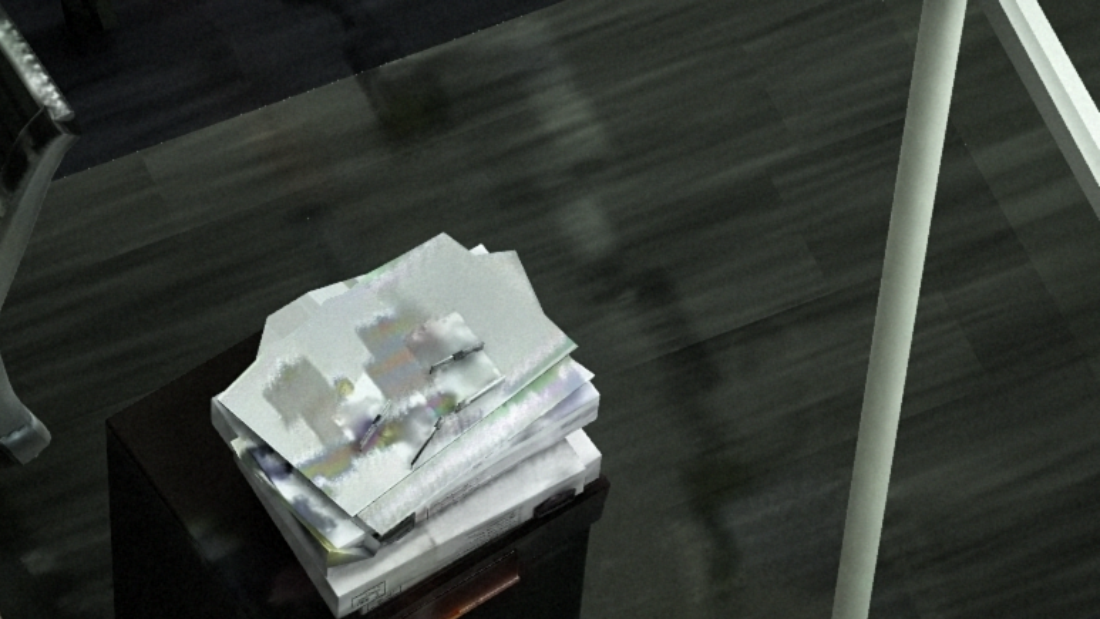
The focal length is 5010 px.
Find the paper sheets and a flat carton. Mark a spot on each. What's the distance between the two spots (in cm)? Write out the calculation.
Paper sheets: at (423, 387), depth ≈ 487.5 cm
Flat carton: at (454, 524), depth ≈ 487.8 cm
Gap across the image ≈ 13.6 cm
Depth gap = 487.8 - 487.5 = 0.3 cm
Total distance = √(gap across the image² + depth gap²) = √(13.6² + 0.3²) = 13.6 cm
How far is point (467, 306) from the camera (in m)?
4.920
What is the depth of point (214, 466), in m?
5.016
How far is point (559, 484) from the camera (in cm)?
490.9
